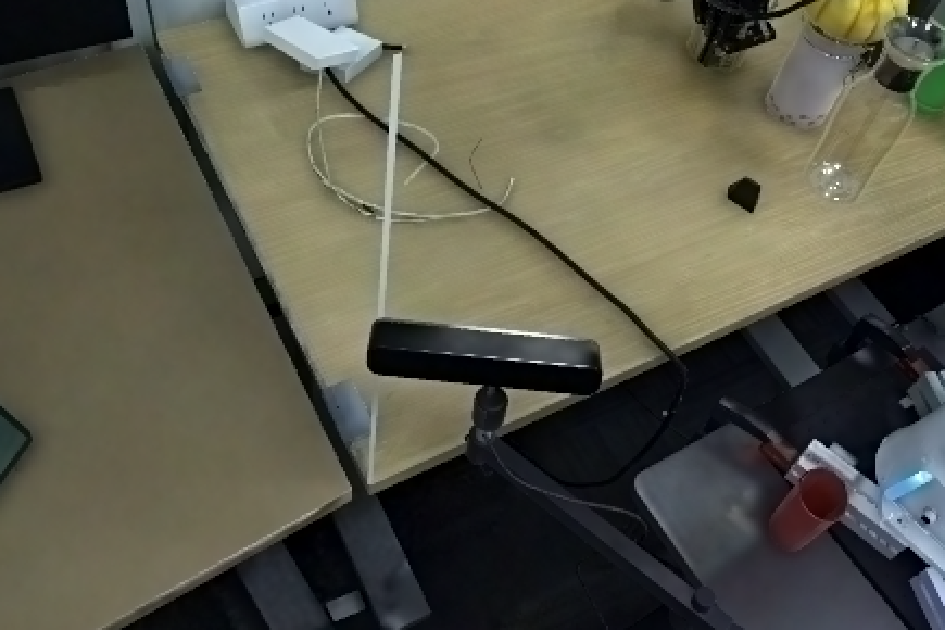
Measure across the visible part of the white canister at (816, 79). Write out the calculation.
Physical size ≈ 8.7 cm
Edges: (782, 63), (840, 90)
Apparent size = sqrt((840 - 782)^2 + (90 - 63)^2) = 64 px
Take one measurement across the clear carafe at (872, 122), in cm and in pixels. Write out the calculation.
Physical size ≈ 8.6 cm
Edges: (838, 102), (899, 138)
Apparent size = sqrt((899 - 838)^2 + (138 - 102)^2) = 71 px
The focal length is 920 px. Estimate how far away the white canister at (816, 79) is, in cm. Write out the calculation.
Distance = focal length * physical size / apparent size = 920 * 8.7 / 64 = 125.1 cm
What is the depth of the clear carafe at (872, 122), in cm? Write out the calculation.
Distance = focal length * physical size / apparent size = 920 * 8.6 / 71 = 111.4 cm
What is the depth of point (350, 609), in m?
1.596
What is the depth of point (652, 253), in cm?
116.3
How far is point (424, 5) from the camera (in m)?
1.401
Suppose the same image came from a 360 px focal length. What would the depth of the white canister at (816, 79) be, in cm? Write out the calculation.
Distance = focal length * physical size / apparent size = 360 * 8.7 / 64 = 48.9 cm
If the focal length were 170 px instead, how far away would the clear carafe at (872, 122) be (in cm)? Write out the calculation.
Distance = focal length * physical size / apparent size = 170 * 8.6 / 71 = 20.6 cm
